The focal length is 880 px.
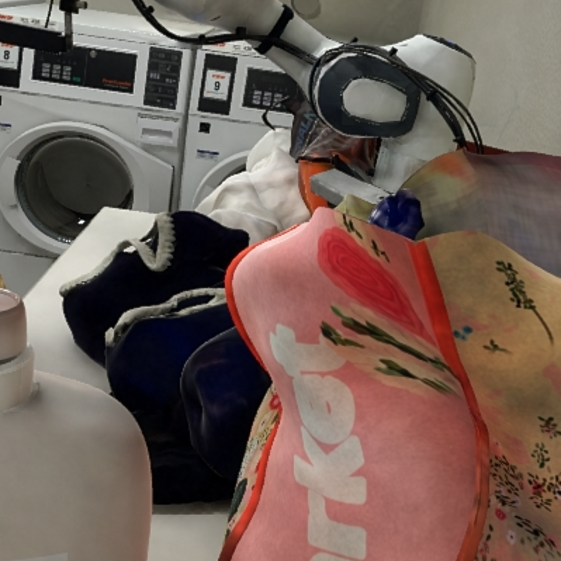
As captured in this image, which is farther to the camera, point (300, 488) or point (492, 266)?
point (300, 488)

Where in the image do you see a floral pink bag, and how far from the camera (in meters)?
(471,554), 0.487 meters

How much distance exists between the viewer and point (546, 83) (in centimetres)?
148.8

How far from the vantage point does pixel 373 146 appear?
1.35 m

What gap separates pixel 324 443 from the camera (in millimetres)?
528

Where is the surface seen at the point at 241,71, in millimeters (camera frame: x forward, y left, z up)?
(2879, 129, 692)

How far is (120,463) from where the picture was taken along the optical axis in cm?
53.3

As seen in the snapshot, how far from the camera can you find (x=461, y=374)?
45.0 cm

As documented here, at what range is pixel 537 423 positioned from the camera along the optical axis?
442 mm

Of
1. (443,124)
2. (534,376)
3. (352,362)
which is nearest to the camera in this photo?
(534,376)

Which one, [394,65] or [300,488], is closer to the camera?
[300,488]

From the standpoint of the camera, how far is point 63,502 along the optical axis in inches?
20.33

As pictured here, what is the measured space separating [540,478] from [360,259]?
0.14 metres

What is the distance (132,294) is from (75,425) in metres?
0.58

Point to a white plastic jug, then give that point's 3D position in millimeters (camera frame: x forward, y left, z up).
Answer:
[45,516], at (514, 133, -134)

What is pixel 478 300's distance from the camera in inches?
17.25

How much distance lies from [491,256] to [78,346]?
792 millimetres

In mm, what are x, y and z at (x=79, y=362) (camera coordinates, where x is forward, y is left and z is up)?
(1103, 248, -100)

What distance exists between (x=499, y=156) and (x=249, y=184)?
61.6 centimetres
